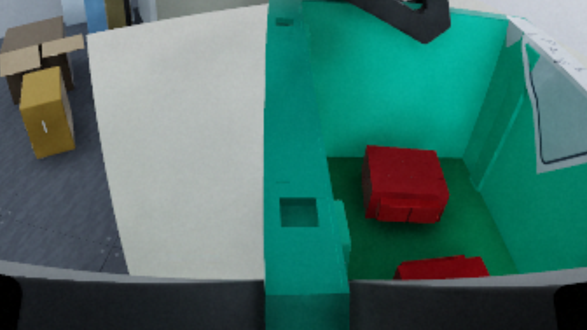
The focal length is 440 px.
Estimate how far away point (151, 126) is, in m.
0.43
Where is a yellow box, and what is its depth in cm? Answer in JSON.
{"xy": [56, 114], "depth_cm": 145.4}
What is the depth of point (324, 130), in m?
0.20
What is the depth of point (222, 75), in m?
0.52
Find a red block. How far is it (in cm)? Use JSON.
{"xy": [420, 180], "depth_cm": 17.0}
